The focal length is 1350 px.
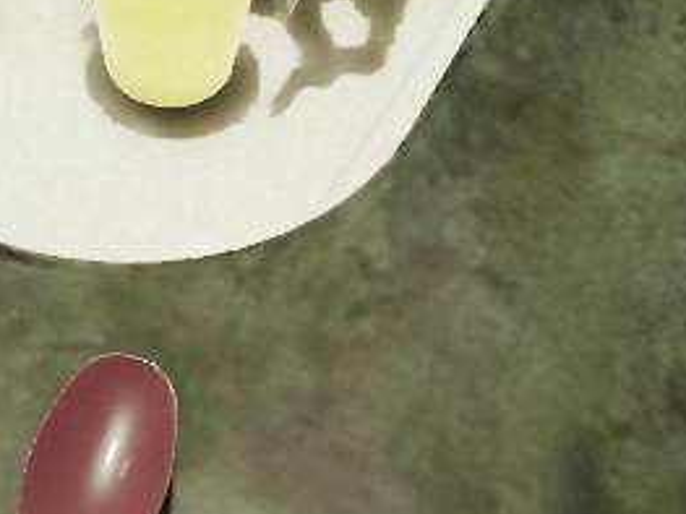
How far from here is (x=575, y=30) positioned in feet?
1.101

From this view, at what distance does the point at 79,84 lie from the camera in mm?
592

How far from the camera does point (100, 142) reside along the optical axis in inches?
22.61

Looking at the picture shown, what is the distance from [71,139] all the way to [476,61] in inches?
11.38

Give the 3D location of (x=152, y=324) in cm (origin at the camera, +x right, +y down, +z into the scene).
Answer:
(-3.8, 1.4, 27.0)

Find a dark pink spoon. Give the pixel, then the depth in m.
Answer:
(69, 497), 0.242 m

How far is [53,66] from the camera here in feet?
1.957

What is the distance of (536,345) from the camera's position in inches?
11.05

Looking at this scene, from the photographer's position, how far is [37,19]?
612 millimetres

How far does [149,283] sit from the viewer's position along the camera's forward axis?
27.6 centimetres

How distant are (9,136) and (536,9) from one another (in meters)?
0.299

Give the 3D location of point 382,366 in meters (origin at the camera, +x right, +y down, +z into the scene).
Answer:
(0.008, 0.022, 0.272)

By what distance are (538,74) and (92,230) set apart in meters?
0.267

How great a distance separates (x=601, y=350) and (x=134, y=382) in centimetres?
9.6

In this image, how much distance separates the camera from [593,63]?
330mm
